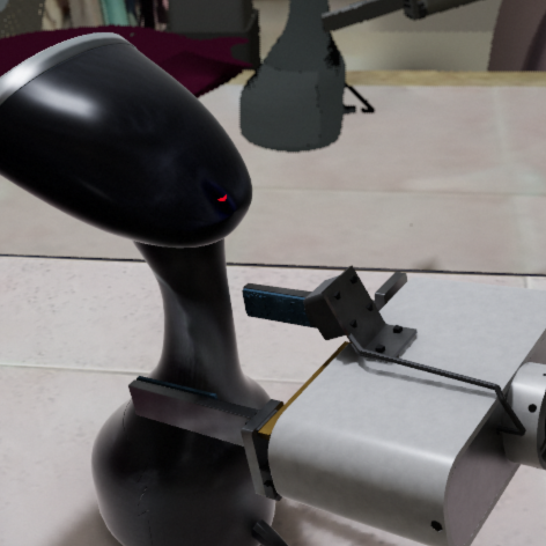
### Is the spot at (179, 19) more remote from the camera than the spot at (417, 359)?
Yep

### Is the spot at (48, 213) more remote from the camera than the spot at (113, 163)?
Yep

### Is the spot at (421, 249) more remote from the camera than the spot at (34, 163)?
Yep

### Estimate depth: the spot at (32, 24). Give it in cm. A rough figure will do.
~81 cm

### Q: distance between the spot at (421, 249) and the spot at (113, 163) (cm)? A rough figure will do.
~45 cm

